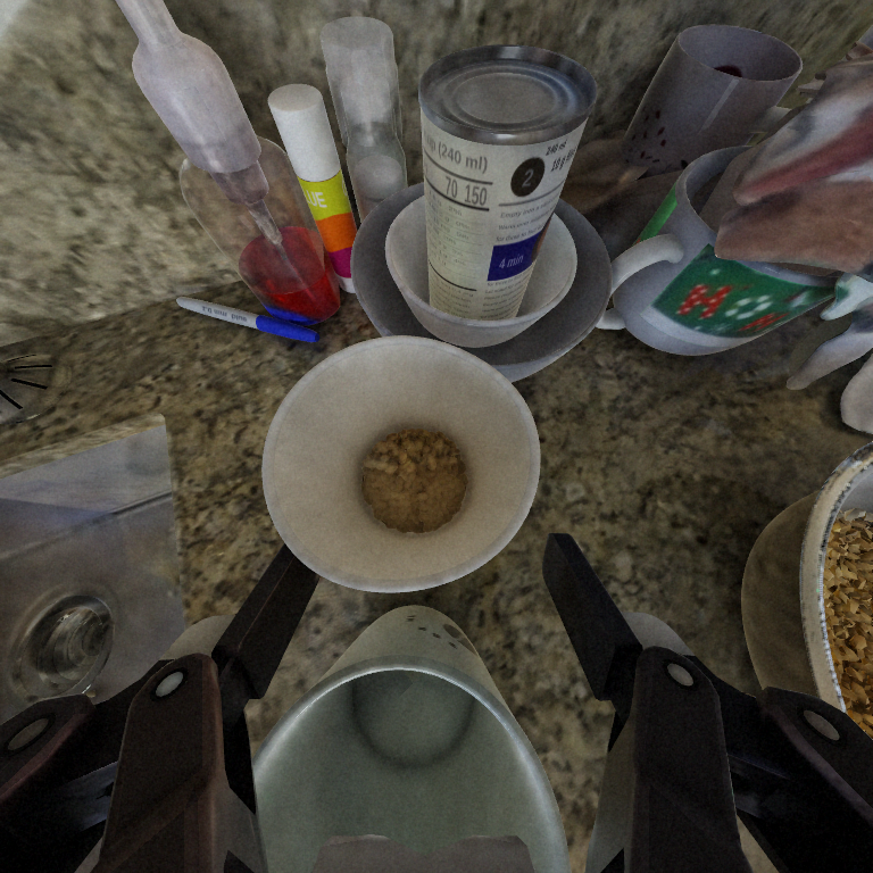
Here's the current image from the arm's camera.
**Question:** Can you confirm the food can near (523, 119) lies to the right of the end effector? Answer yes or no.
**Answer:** Yes

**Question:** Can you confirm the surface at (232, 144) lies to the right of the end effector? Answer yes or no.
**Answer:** No

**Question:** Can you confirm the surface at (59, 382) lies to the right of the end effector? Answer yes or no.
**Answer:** No

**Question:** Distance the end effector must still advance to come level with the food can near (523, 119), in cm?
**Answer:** 5.9 cm

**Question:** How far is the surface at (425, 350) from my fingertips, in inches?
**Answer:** 2.9 in

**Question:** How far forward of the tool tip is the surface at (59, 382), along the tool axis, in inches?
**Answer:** 4.7 in

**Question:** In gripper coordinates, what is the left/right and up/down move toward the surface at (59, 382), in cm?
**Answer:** 30.1 cm to the left and 4.2 cm up

